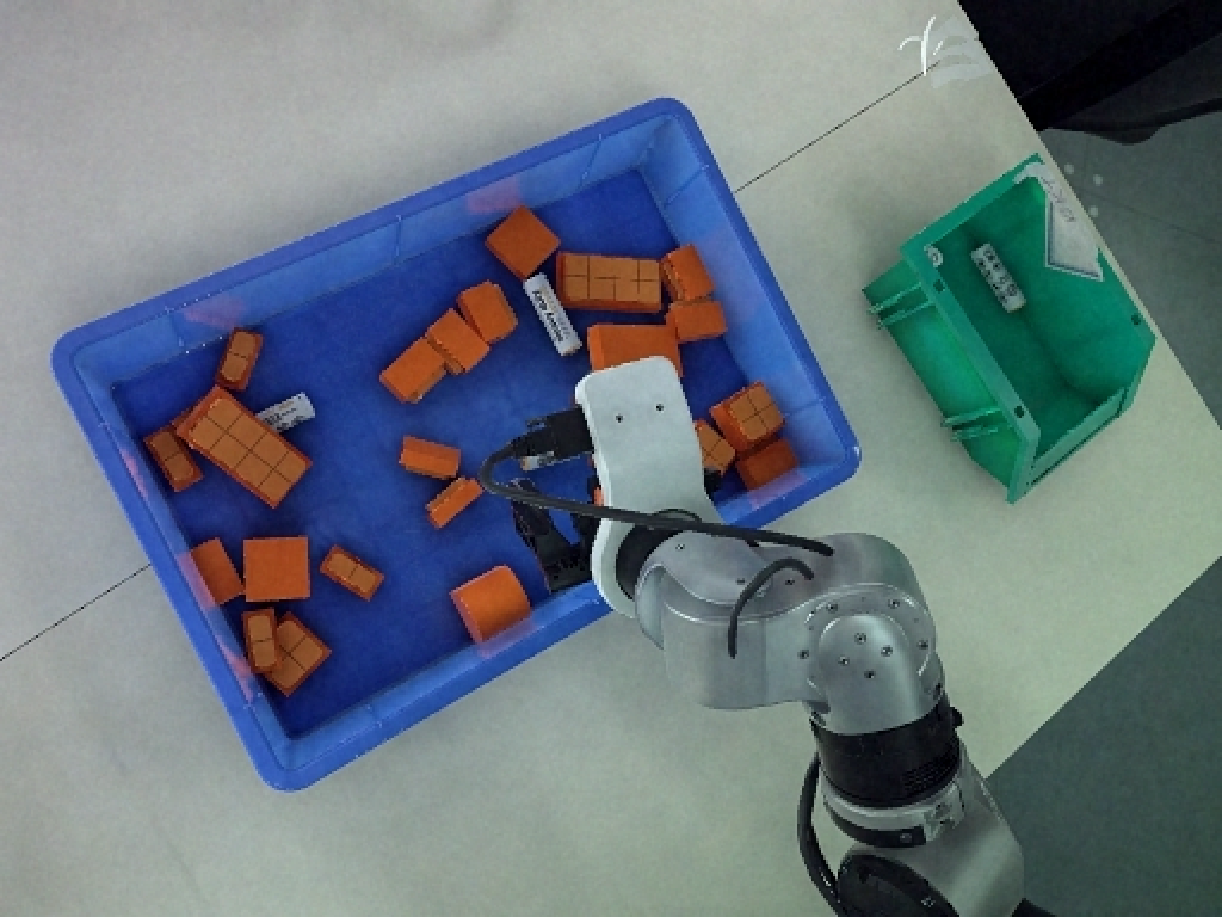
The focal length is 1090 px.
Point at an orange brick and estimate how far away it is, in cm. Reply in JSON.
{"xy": [418, 373], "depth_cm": 61.1}
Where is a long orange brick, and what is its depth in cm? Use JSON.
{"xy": [621, 287], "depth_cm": 65.6}
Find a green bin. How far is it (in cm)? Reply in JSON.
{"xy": [1094, 340], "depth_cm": 71.7}
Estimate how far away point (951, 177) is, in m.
0.758
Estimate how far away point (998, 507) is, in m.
0.731
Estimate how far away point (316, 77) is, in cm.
64.0
